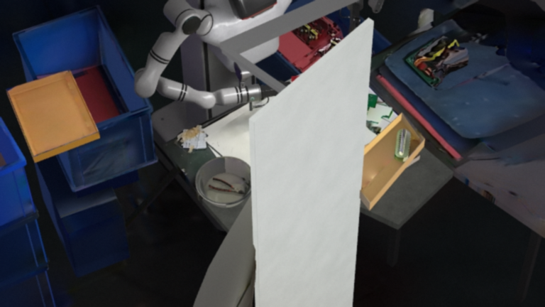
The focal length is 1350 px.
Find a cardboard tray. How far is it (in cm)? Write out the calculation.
Position in the image: (51, 104)
Endpoints: (20, 126), (84, 101)
Size in pixels = sqrt((84 - 20)^2 + (126 - 101)^2) = 69 px
True size ≈ 23.7 cm
Distance = focal length * true size / size in pixels = 1350 * 23.7 / 69 = 463.7 cm
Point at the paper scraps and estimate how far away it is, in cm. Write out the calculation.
Position in the image: (186, 138)
Endpoints: (174, 141), (205, 141)
Size in pixels = 205 - 174 = 31 px
True size ≈ 10.6 cm
Distance = focal length * true size / size in pixels = 1350 * 10.6 / 31 = 461.6 cm
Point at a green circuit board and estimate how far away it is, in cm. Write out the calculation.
Position in the image: (428, 59)
Endpoints: (416, 74), (458, 44)
Size in pixels = sqrt((458 - 416)^2 + (74 - 44)^2) = 52 px
True size ≈ 18.4 cm
Distance = focal length * true size / size in pixels = 1350 * 18.4 / 52 = 477.7 cm
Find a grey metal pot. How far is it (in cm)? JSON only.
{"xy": [218, 198], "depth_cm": 447.5}
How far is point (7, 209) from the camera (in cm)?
447.9
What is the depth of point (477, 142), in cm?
472.4
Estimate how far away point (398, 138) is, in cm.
450.7
